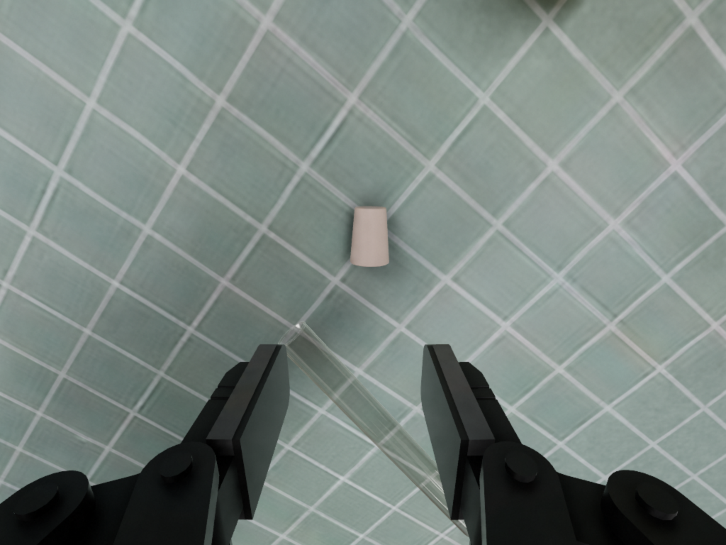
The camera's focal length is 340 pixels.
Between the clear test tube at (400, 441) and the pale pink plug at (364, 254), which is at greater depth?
Probably the clear test tube.
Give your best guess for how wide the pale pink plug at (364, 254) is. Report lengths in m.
Around 0.017 m across.
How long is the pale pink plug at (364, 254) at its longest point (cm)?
Roughly 2.8 cm.
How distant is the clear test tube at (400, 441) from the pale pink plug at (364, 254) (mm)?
Somewhere around 119 mm.
